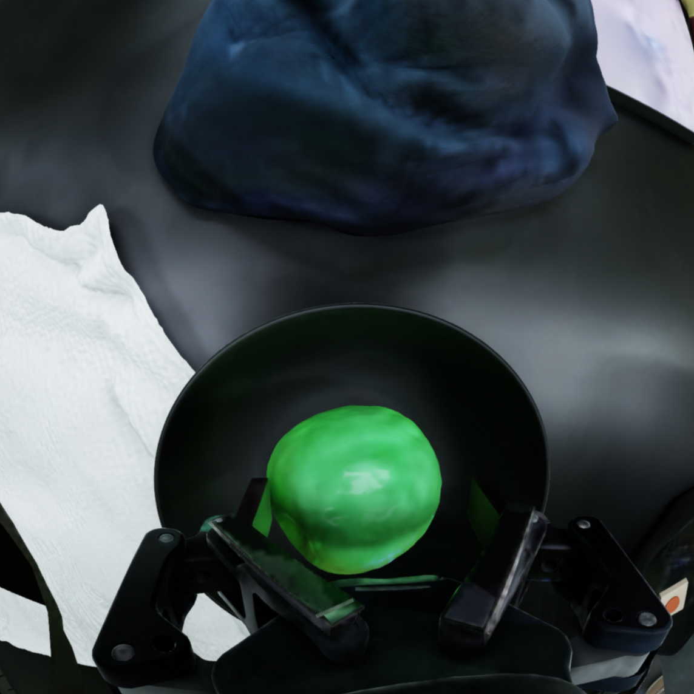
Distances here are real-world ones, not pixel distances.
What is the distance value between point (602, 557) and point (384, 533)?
80 mm

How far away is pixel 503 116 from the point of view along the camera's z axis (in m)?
0.121

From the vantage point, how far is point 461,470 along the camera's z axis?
7.88 inches

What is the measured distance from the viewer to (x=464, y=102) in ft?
0.347

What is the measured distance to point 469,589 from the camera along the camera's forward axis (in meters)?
0.079

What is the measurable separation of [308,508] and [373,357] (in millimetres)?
78

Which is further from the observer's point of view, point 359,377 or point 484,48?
point 359,377

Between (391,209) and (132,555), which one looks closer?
(391,209)

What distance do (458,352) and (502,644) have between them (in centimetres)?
11.2

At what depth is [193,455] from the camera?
6.65 inches

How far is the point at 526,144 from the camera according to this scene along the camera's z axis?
0.433 ft

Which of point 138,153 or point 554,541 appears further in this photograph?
point 138,153

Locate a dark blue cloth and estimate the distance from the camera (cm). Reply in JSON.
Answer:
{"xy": [468, 44], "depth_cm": 8.0}

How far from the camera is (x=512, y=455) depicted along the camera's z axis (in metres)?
0.172

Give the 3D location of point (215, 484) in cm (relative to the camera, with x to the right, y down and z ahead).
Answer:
(-6.6, 6.9, 18.5)

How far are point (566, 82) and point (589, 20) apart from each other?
3.4cm

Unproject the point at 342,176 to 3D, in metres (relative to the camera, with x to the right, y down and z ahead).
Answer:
(-0.002, -0.064, 0.140)

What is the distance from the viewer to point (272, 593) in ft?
0.270

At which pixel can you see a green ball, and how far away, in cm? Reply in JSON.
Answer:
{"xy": [356, 495], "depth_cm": 14.0}
